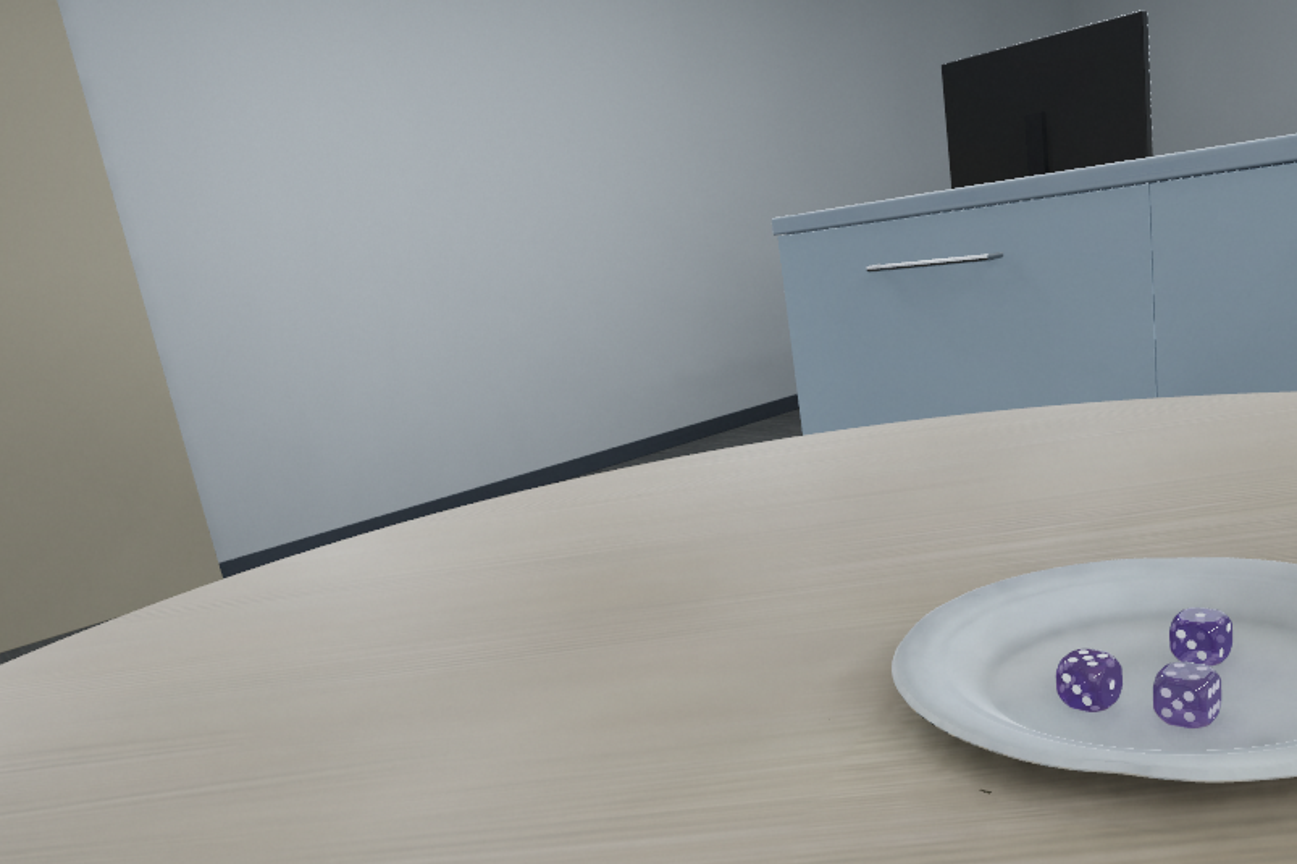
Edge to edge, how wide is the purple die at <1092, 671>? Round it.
2cm
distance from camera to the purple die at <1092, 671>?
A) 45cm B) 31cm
B) 31cm
